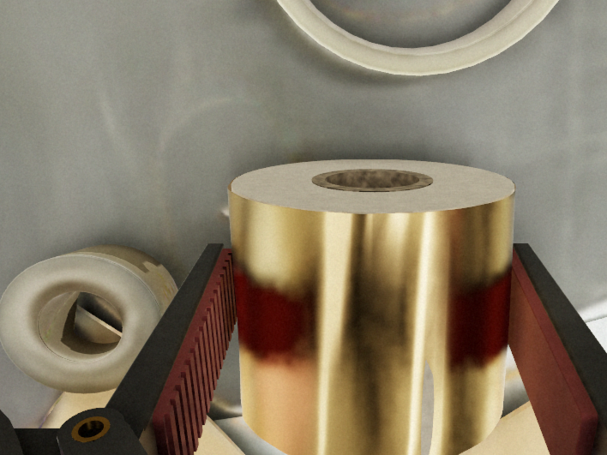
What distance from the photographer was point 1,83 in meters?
0.21

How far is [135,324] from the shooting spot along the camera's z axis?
18.9 centimetres

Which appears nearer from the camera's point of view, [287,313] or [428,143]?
[287,313]

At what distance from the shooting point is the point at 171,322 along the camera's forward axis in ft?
0.48

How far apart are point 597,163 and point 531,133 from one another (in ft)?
0.08

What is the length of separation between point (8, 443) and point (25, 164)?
0.12 m

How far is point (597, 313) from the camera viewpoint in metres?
0.21

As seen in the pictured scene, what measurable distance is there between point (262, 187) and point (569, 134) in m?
0.10

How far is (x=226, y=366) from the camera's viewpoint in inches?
8.87

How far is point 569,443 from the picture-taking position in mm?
120

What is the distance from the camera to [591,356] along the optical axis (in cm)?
12.8

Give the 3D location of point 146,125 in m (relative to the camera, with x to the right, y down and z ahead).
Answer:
(-0.049, -0.032, 0.206)

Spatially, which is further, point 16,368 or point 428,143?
point 16,368

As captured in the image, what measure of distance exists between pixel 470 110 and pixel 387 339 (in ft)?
0.29

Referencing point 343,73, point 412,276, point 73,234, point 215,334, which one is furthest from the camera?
point 73,234

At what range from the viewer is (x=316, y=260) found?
0.454 feet

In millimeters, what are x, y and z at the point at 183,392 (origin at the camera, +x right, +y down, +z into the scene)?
(-24, 33, 129)

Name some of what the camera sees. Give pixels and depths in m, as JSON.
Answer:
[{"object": "thin off-white ring", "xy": [532, 4], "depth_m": 0.162}, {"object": "small tape roll", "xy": [30, 306], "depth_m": 0.187}, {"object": "gold foil roll", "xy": [367, 384], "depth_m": 0.143}]
